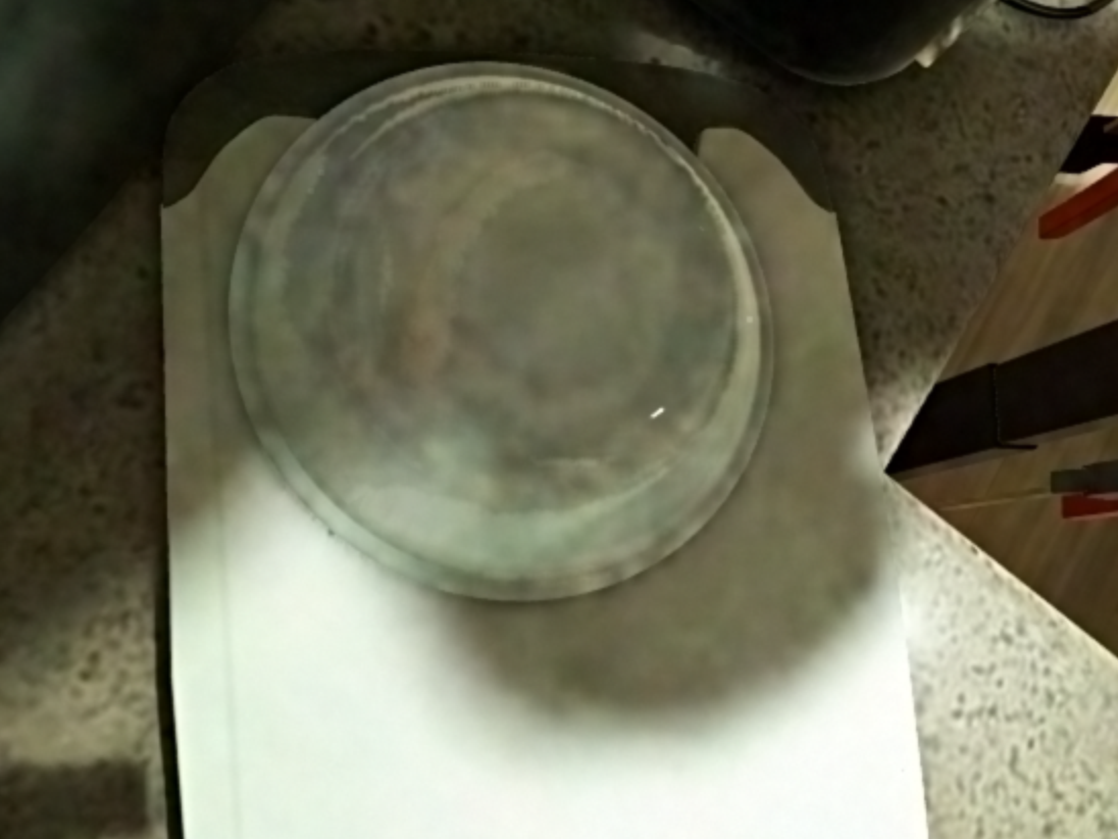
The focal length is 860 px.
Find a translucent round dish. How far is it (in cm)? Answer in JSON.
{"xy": [482, 317], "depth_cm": 23.7}
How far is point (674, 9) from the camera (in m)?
0.325
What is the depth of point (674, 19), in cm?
32.5
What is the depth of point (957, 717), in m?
0.318
